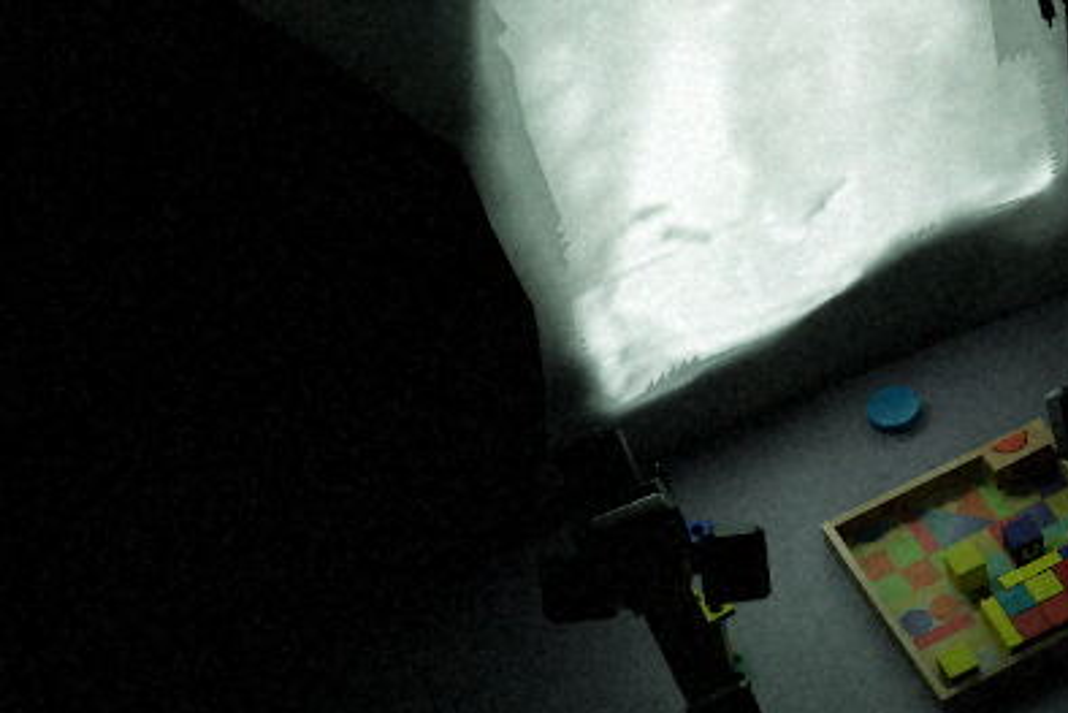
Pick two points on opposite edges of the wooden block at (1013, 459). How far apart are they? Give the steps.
Real size ≈ 6.7 cm
Edges: (984, 474), (1048, 442)
Size in pixels = √((1048 − 984)² + (474 − 442)²) = 72 px
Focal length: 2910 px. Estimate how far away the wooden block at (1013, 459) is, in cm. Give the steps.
Distance = focal length × real size ÷ size in pixels = 2910 × 6.7 ÷ 72 = 270.8 cm
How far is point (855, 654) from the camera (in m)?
2.62
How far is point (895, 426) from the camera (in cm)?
277.2
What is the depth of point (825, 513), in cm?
273.3
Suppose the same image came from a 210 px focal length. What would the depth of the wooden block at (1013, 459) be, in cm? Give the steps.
Distance = focal length × real size ÷ size in pixels = 210 × 6.7 ÷ 72 = 19.5 cm
